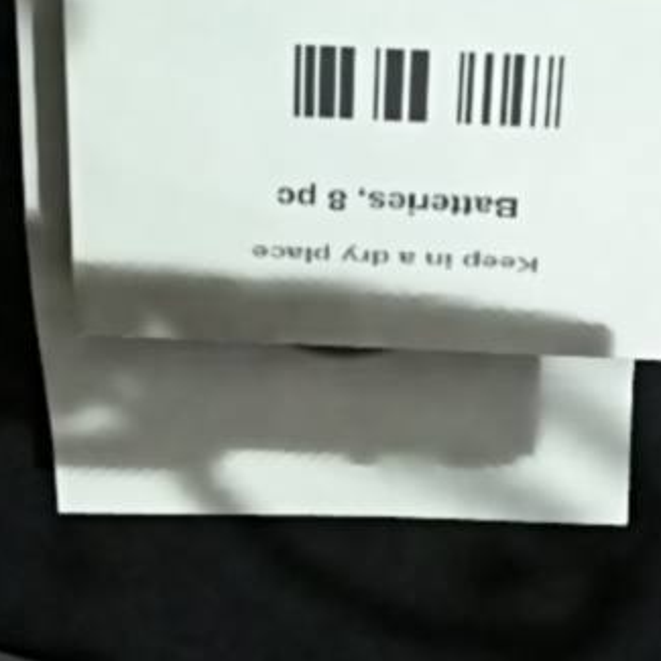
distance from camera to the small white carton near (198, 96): 19.1 centimetres.
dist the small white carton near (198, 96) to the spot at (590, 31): 4.8 centimetres.
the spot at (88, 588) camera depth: 25.2 centimetres.
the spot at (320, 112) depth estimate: 19.1 centimetres.
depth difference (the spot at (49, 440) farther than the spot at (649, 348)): 4.2 centimetres.
